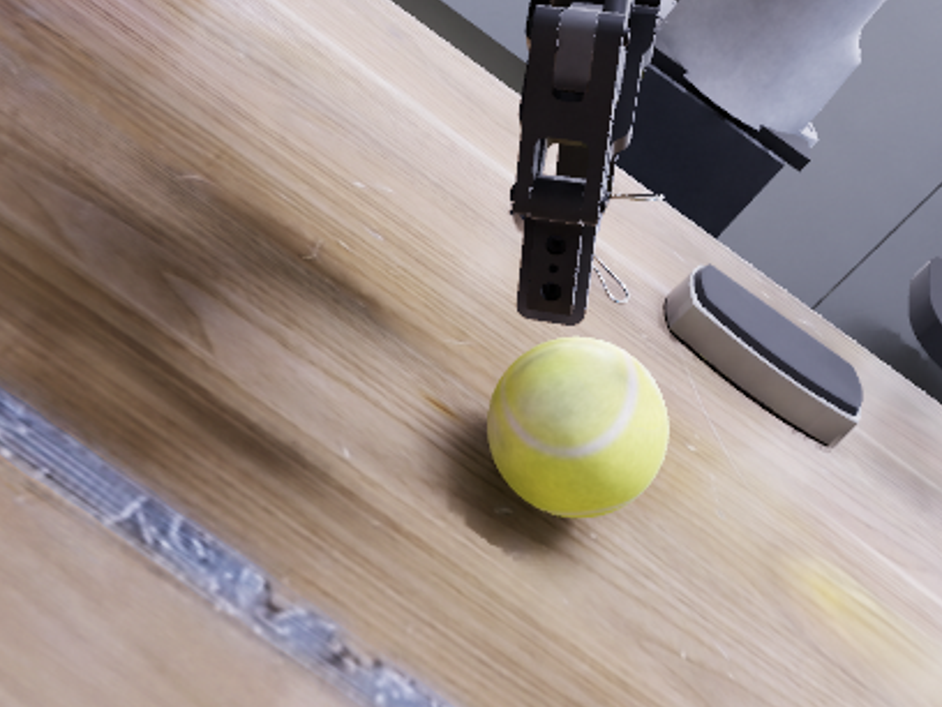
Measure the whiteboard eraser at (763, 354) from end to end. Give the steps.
Actual span: about 11.5 cm
Edge pixels: (672, 289), (858, 423)
Apparent span = sqrt((858 - 672)^2 + (423 - 289)^2) = 229 px
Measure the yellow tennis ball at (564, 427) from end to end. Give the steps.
Actual span: about 6.4 cm
Edge pixels: (487, 427), (668, 427)
Apparent span = 668 - 487 = 181 px
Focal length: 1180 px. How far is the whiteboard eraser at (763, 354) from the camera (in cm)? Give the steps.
Distance = focal length * actual span / apparent span = 1180 * 11.5 / 229 = 59.3 cm
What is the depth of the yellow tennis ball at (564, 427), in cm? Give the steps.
Distance = focal length * actual span / apparent span = 1180 * 6.4 / 181 = 41.7 cm
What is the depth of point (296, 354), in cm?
43.6
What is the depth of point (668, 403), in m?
0.560
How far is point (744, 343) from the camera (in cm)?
60.0
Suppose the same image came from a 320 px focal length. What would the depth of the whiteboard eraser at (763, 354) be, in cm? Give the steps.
Distance = focal length * actual span / apparent span = 320 * 11.5 / 229 = 16.1 cm
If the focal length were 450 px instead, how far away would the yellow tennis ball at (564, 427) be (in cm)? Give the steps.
Distance = focal length * actual span / apparent span = 450 * 6.4 / 181 = 15.9 cm
